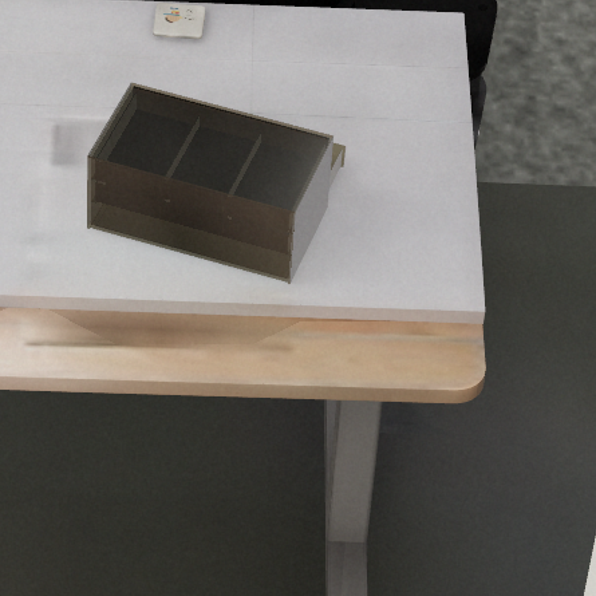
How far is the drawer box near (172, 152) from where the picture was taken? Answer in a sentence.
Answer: The depth is 2.88 m.
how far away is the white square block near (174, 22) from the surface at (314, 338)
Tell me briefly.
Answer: Best guess: 0.50 m.
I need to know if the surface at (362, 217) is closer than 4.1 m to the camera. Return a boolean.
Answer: True
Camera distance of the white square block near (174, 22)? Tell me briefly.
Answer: Roughly 3.18 m from the viewpoint.
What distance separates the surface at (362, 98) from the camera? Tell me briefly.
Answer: Around 3.11 m.
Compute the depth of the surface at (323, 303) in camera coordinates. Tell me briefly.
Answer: Somewhere near 2.88 m.
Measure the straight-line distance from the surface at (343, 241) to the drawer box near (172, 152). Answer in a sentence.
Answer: I get 0.21 m.
